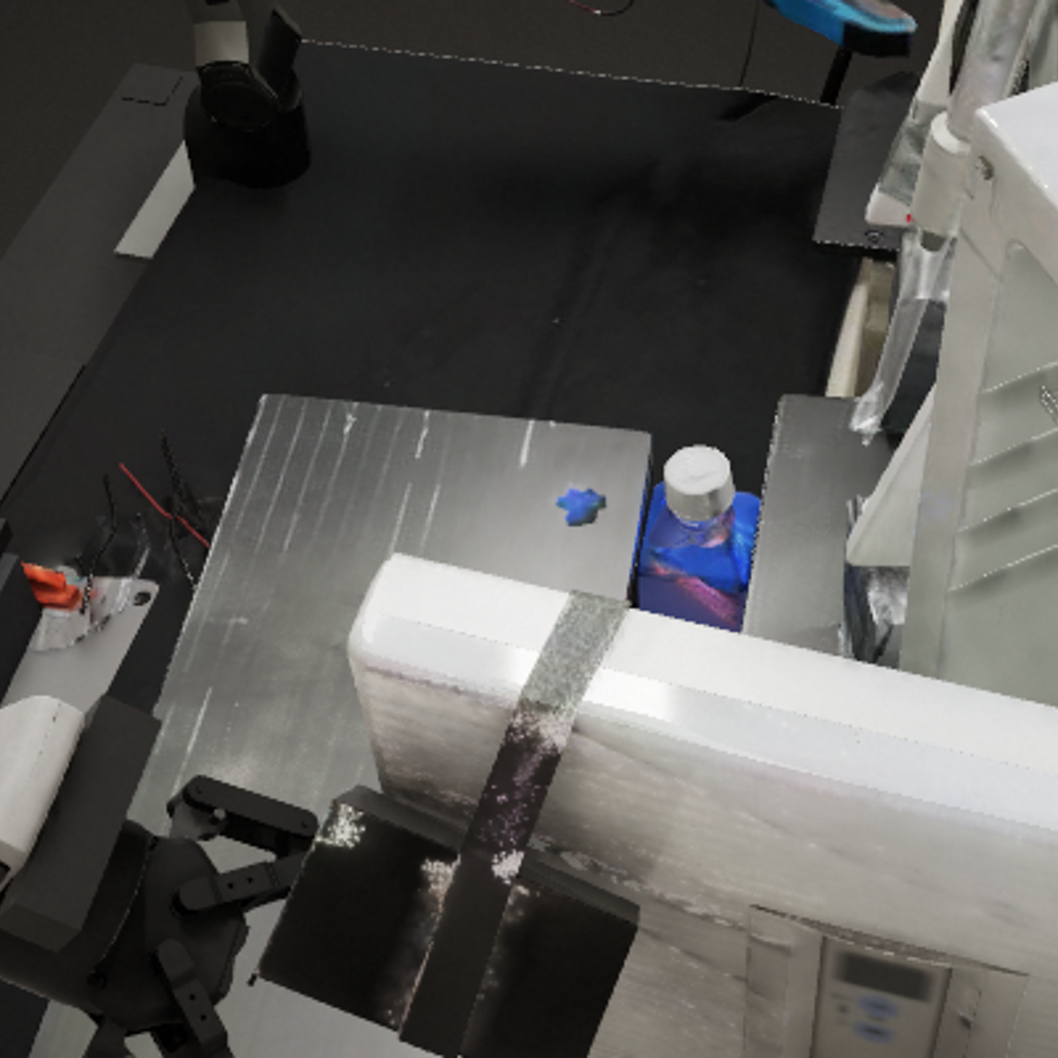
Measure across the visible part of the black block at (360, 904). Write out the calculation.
Real size: about 6.5 cm
Edge pixels: (324, 1001), (399, 801)
Size in the image = sqrt((399 - 324)^2 + (1001 - 801)^2) = 214 px
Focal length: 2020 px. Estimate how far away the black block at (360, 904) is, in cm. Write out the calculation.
Depth = focal length * real size / size in the image = 2020 * 6.5 / 214 = 61.4 cm
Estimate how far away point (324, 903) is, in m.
0.585
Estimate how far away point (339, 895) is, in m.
0.585
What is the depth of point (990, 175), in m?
0.726
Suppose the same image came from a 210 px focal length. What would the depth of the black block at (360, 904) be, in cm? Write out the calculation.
Depth = focal length * real size / size in the image = 210 * 6.5 / 214 = 6.4 cm
